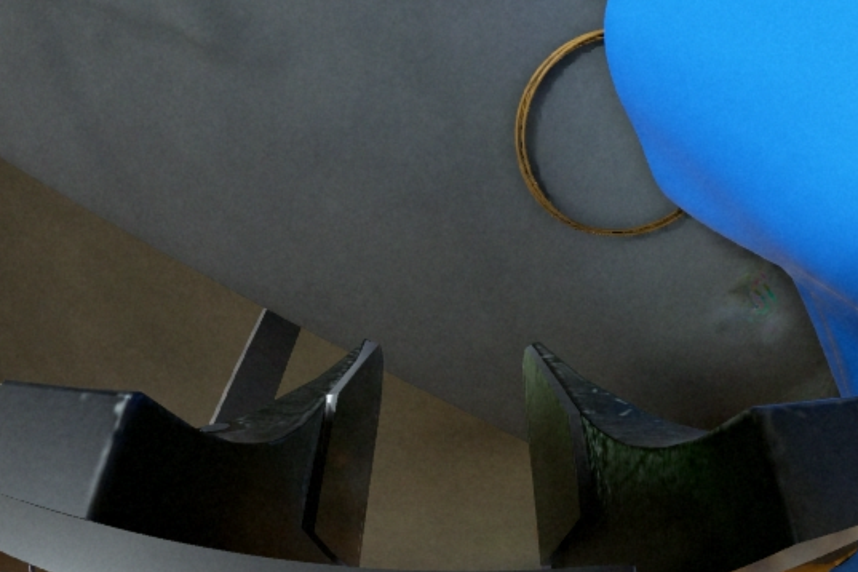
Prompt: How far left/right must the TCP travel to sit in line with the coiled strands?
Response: right: 36 mm

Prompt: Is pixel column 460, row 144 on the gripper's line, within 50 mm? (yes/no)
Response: yes

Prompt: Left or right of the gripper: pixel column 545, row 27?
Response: right

